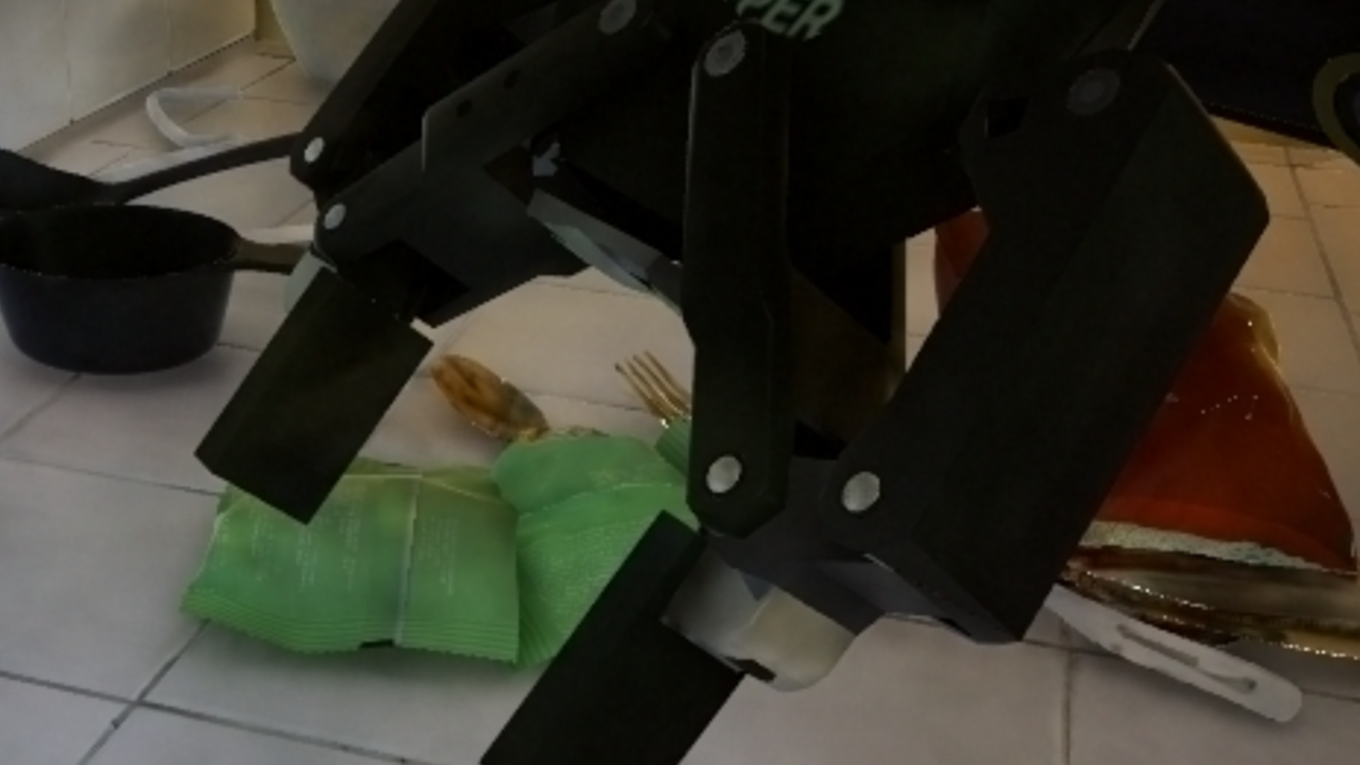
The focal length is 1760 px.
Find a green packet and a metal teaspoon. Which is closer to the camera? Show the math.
Green packet: pixel (373, 564), depth ≈ 47.5 cm
Metal teaspoon: pixel (461, 388), depth ≈ 59.6 cm
Comparison: 47.5 < 59.6
Closer: green packet
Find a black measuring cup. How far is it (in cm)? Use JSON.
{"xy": [150, 288], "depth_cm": 59.7}
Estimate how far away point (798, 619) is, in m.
0.20
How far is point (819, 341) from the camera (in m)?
0.21
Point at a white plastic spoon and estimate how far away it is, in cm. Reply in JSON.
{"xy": [1156, 658], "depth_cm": 46.3}
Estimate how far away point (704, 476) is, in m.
0.20
